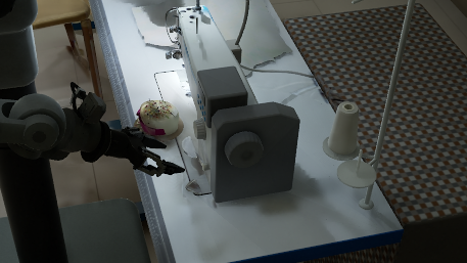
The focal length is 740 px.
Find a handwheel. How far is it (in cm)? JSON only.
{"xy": [243, 142], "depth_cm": 150.1}
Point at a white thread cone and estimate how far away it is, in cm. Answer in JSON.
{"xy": [347, 141], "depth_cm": 154.0}
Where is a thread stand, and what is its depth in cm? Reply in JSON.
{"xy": [364, 173], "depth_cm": 153.0}
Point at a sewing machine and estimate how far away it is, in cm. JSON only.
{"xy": [225, 89], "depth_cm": 151.8}
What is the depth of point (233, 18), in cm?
215.1
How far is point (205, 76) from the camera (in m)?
1.55
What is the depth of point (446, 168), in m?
1.79
